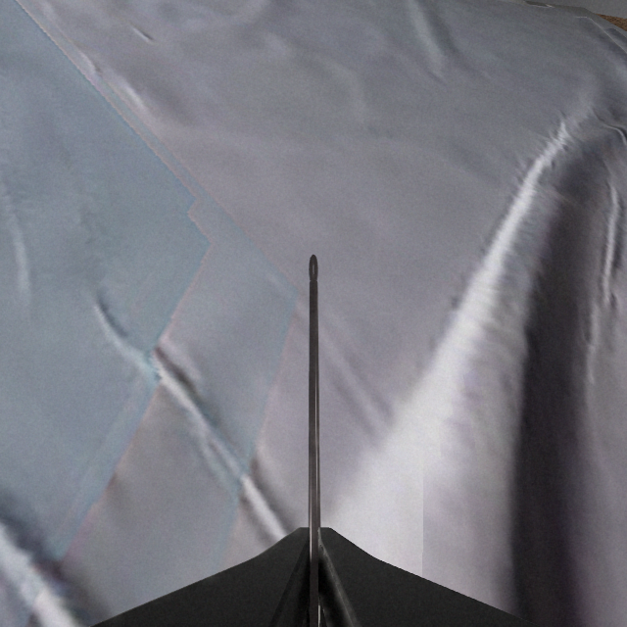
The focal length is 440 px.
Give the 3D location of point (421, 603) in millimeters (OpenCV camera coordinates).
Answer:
(10, 28, 42)

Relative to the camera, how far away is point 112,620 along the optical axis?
3.8 centimetres

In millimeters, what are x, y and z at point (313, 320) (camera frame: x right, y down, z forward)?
(0, 2, 137)

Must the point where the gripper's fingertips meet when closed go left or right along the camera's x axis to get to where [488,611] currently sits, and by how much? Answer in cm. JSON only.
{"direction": "right", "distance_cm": 1.6}

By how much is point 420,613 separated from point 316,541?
2.52 inches

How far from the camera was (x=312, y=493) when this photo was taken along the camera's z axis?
0.104 metres

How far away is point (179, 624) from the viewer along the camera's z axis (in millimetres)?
37

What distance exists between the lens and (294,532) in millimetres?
86

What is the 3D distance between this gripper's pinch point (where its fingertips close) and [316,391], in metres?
0.041

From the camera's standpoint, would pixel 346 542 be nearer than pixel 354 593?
No

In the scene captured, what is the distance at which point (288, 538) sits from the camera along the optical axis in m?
0.079

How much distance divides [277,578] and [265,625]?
1.6 centimetres

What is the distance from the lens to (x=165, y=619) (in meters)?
0.038

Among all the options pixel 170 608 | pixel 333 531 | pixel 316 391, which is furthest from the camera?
pixel 316 391

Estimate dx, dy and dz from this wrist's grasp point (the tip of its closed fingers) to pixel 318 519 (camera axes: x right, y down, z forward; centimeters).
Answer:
(0.1, -0.5, 0.6)

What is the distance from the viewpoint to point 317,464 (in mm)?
109

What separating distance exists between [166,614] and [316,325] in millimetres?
101

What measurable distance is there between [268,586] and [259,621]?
0.037 feet

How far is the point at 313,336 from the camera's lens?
13.3 cm

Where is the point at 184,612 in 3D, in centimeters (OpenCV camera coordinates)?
(-1.2, 2.7, 4.0)

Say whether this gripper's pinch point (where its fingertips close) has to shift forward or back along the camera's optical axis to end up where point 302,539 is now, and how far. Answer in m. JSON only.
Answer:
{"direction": "back", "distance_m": 0.017}

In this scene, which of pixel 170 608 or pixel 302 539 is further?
pixel 302 539

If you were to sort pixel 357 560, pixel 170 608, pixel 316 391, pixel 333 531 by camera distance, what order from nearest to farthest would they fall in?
1. pixel 170 608
2. pixel 357 560
3. pixel 333 531
4. pixel 316 391

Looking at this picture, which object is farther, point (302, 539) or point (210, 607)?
point (302, 539)

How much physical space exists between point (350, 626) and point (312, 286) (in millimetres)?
113

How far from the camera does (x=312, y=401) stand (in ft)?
0.393

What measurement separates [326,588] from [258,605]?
0.026 meters
